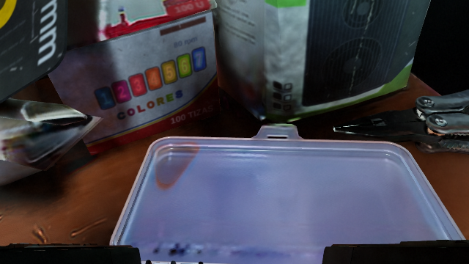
what correction lines the end effector up with pixel [86, 20]? horizontal and vertical
Use centimeters. Answer: Left: 7.3 centimetres; up: 3.9 centimetres.
Work out how far the gripper fingertips are from the silver folding multitool pliers at pixel [430, 136]. Use centimeters. Answer: 17.5 centimetres.
In image terms, is the shiny packaging at pixel [42, 127] left of the end effector? Yes or no? Answer: Yes.
Can you confirm the jaws are lined up with pixel [245, 52] to within 3 centimetres? Yes or no? Answer: Yes.
Find the left/right offset of pixel [2, 0] relative to the tips of the gripper. Use centimeters. Answer: Left: 8.8 centimetres.
